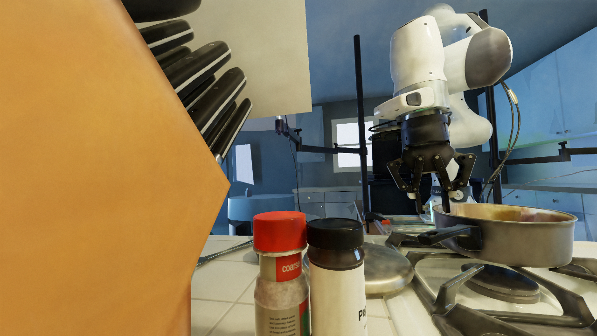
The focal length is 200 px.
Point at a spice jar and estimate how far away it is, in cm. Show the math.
Position in the image: (278, 293)
Edges: (253, 290), (309, 288)
Apparent size = √((309 - 253)² + (290 - 288)²) = 56 px
Actual size ≈ 4.3 cm
Distance = focal length · actual size / apparent size = 200 · 4.3 / 56 = 15.4 cm
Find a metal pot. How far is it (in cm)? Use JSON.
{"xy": [486, 229], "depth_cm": 26.9}
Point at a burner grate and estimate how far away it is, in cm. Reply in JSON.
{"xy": [580, 314], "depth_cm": 18.6}
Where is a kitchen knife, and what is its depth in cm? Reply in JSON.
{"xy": [186, 72], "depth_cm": 13.5}
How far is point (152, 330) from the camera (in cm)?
7.7
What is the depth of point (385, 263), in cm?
27.3
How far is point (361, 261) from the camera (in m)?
0.143
